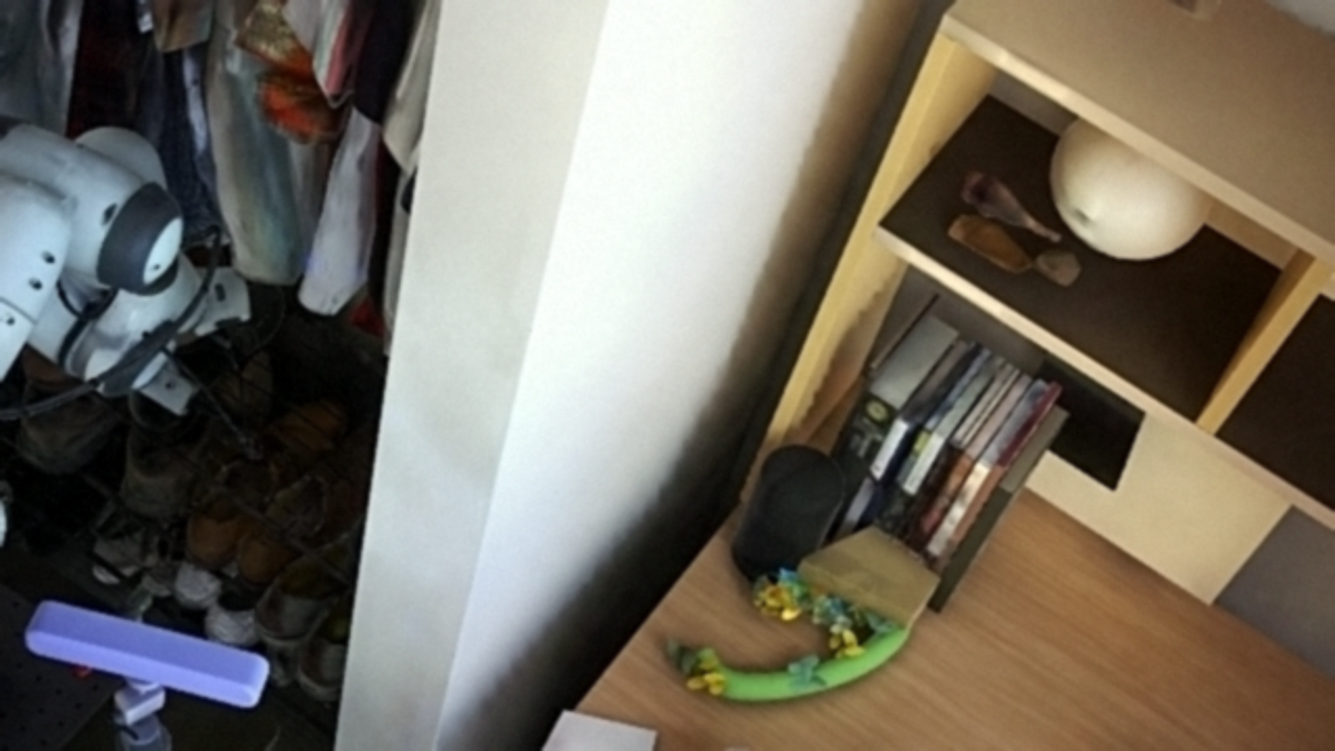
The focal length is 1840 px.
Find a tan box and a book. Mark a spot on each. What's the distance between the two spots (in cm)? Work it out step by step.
Tan box: at (843, 574), depth ≈ 206.1 cm
Book: at (966, 495), depth ≈ 198.2 cm
Gap across the image ≈ 15.7 cm
Depth gap = 206.1 - 198.2 = 7.9 cm
Total distance = √(gap across the image² + depth gap²) = √(15.7² + 7.9²) = 17.6 cm
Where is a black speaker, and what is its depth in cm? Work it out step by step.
Position in the image: (795, 514)
Edge pixels: (749, 497), (825, 535)
Span in the image = √((825 - 749)² + (535 - 497)²) = 85 px
Physical span ≈ 9.6 cm
Depth = focal length · physical span / span in the image = 1840 · 9.6 / 85 = 207.8 cm
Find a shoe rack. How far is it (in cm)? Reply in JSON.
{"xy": [211, 482], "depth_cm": 231.5}
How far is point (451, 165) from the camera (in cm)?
137.7
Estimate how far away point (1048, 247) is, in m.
1.83
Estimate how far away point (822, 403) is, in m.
2.19
